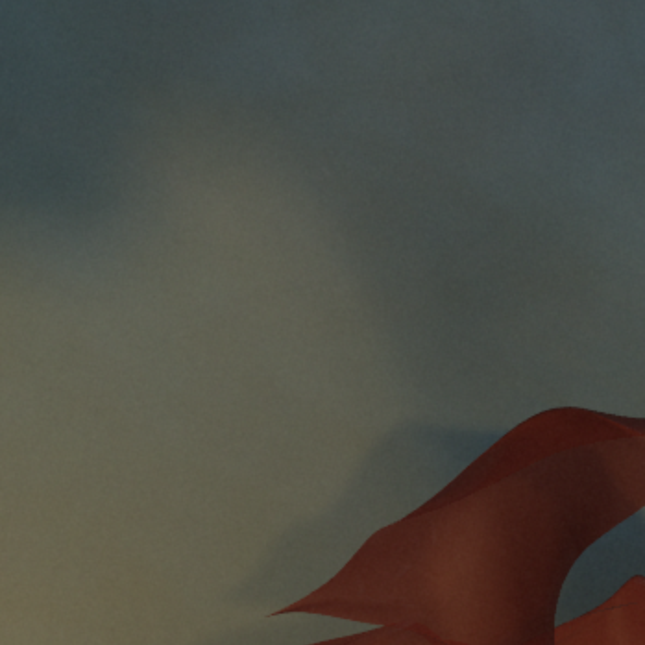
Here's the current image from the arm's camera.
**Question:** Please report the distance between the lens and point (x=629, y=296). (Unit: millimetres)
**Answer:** approx. 320mm

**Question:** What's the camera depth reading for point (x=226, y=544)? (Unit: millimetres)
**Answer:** approx. 306mm

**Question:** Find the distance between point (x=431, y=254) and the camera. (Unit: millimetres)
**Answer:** approx. 323mm

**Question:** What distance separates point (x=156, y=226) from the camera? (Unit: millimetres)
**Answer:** approx. 326mm

